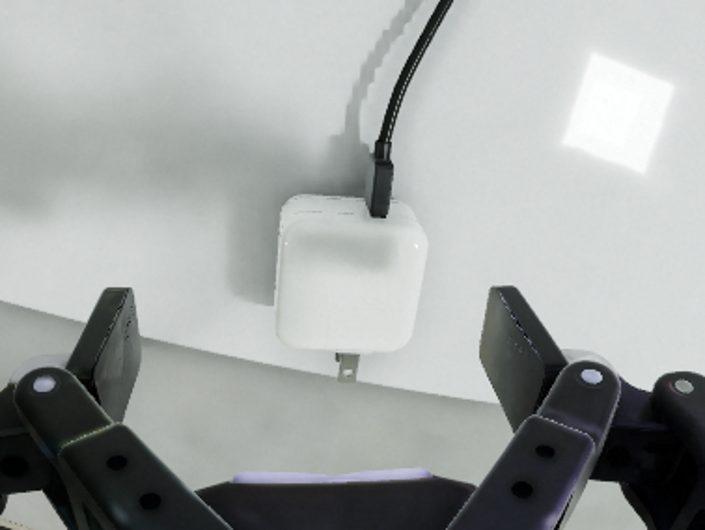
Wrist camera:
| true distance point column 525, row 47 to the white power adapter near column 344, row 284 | 3.8 inches |
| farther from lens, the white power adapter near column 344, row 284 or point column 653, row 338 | Point column 653, row 338 |
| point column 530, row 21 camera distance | 7.2 inches |
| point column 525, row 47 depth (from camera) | 7.3 inches |
